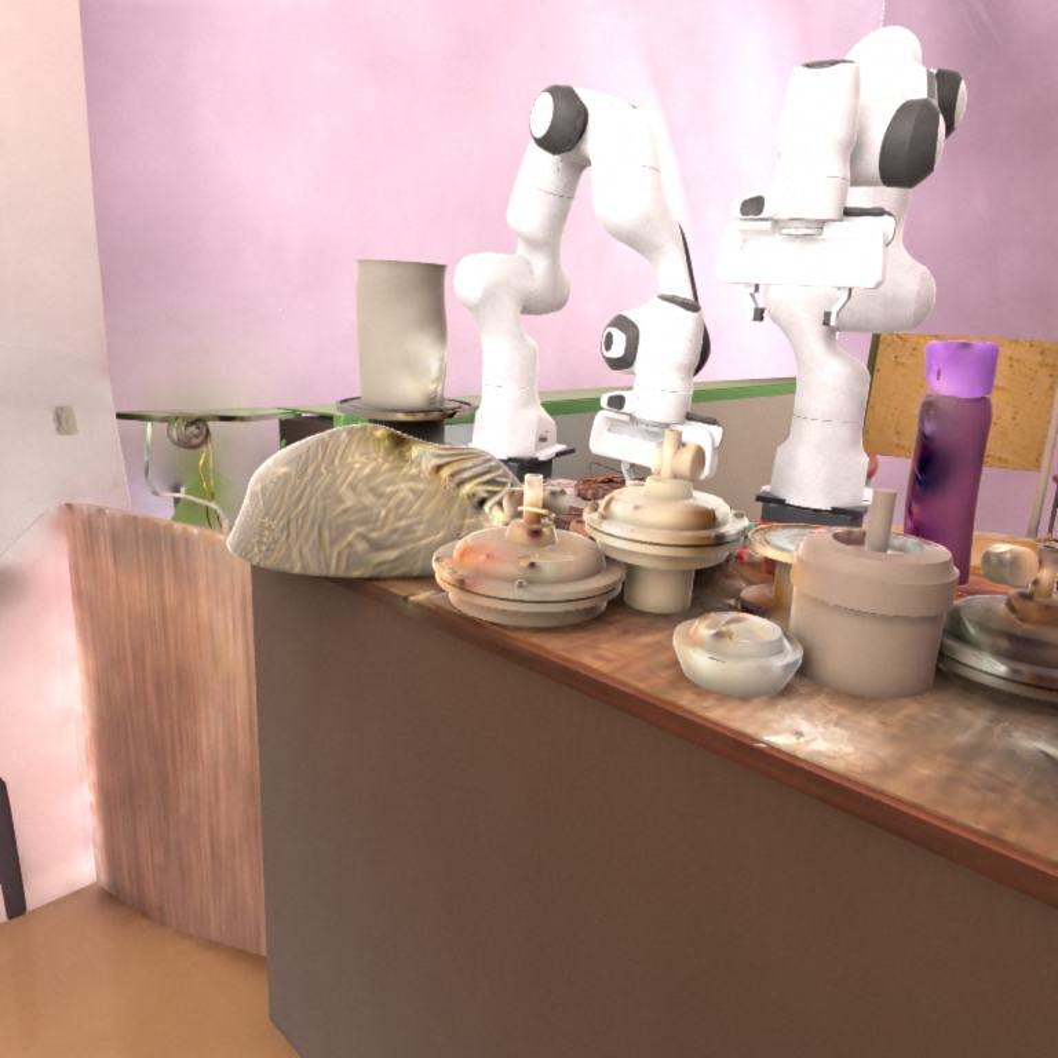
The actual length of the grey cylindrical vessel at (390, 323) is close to 163 millimetres.
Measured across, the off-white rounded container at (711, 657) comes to 99 millimetres.
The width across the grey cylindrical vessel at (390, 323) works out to 107 millimetres.
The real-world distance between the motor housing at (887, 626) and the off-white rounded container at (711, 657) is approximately 140 millimetres.
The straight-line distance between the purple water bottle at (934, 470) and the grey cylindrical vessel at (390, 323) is 634 millimetres.
